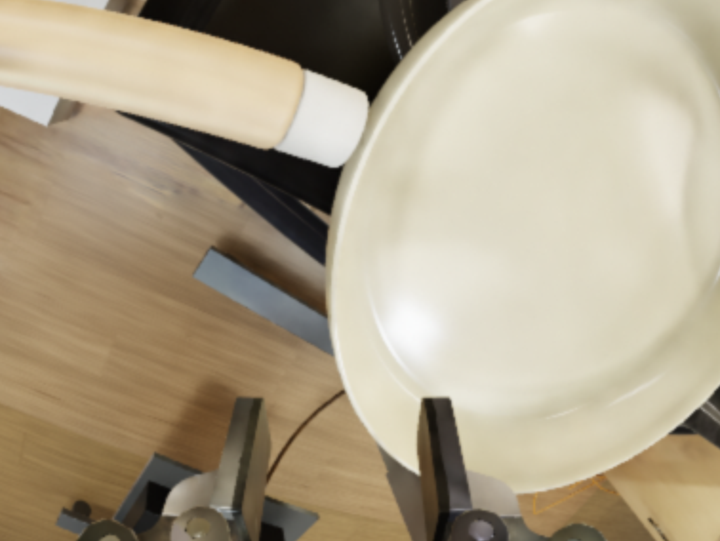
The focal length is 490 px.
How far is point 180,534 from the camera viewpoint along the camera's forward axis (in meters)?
0.080

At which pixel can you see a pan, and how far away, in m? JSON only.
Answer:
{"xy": [543, 212], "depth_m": 0.229}

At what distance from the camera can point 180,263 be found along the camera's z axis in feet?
3.676

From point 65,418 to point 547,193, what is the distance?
1418 millimetres

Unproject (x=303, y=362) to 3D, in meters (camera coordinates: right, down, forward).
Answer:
(-0.154, 0.251, 1.310)

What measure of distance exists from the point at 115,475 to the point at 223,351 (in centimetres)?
58.9

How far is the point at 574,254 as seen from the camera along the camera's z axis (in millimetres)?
244

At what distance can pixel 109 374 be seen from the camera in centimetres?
117.5

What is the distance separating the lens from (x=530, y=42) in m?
0.190

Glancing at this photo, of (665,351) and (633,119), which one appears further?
(665,351)

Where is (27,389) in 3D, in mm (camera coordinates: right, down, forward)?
(-938, 306, 1122)

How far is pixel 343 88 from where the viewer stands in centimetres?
14.8

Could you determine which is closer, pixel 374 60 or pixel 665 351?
pixel 374 60

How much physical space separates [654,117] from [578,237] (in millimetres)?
79

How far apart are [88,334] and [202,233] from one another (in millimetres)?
411

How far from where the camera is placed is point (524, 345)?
0.265 metres

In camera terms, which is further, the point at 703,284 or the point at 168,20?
the point at 703,284

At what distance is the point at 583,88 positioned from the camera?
203 millimetres
